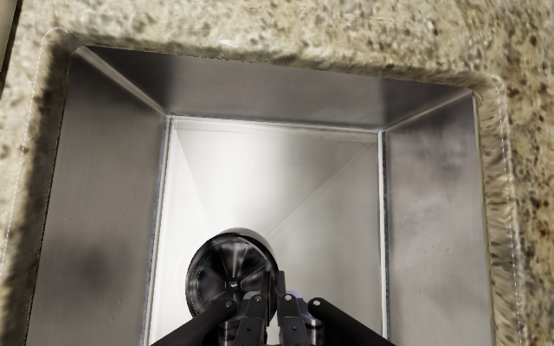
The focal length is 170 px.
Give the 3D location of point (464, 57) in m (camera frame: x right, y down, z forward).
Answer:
(0.181, -0.112, 0.162)

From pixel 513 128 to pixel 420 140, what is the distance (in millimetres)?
81

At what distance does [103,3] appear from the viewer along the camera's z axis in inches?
5.19

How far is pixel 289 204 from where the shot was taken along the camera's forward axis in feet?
0.96

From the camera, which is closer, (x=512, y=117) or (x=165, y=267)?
(x=512, y=117)

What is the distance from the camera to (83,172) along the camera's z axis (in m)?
0.16

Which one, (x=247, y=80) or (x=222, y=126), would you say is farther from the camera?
(x=222, y=126)

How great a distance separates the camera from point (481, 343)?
165 millimetres

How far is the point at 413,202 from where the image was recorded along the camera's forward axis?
0.24m

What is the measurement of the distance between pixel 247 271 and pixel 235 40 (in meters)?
0.20

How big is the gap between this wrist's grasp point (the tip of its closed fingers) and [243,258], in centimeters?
3.6

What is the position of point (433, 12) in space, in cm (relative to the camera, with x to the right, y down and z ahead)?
(15.2, -15.6, 16.3)

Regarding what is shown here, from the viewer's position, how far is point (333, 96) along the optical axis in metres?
0.21

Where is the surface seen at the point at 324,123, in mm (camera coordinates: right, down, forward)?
(82, -87, 292)

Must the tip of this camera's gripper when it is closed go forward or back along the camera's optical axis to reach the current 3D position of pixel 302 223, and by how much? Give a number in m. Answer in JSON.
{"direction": "forward", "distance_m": 0.138}

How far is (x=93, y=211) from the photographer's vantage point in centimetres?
16.6

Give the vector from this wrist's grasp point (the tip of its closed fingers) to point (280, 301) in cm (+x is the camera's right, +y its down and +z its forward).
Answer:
(0.5, -1.8, -4.6)

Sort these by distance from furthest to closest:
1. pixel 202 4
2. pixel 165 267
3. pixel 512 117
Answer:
pixel 165 267, pixel 512 117, pixel 202 4

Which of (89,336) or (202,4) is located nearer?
(202,4)

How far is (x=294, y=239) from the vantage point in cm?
29.0

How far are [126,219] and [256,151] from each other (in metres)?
0.20

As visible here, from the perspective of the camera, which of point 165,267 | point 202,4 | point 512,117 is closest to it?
point 202,4

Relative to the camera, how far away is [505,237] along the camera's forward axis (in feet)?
0.51

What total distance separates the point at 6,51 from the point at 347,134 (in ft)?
1.24

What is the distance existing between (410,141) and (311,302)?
0.874 feet

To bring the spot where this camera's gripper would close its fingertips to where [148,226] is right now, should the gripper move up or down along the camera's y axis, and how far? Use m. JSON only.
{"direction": "up", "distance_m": 0.024}

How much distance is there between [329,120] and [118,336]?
407 millimetres
